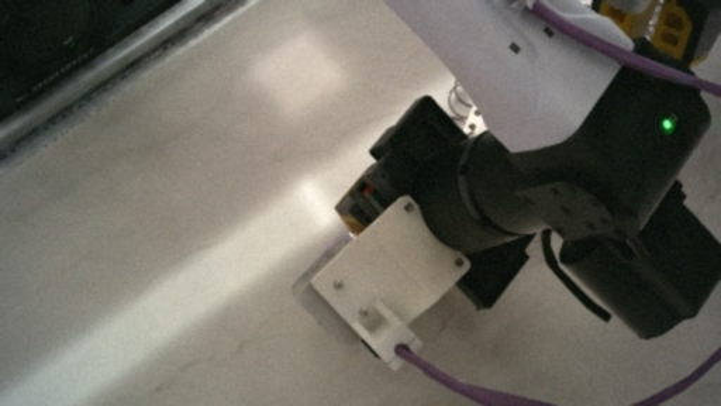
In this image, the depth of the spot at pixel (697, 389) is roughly 1.19 m.
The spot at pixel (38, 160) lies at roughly 1.29 m from the camera.
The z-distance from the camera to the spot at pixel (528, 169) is 1.01 m.
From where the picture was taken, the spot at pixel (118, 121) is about 1.30 m away.
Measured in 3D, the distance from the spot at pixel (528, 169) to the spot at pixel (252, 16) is 0.36 m.
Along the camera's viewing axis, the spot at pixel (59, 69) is 1.31 m out.
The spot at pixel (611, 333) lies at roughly 1.21 m from the camera.
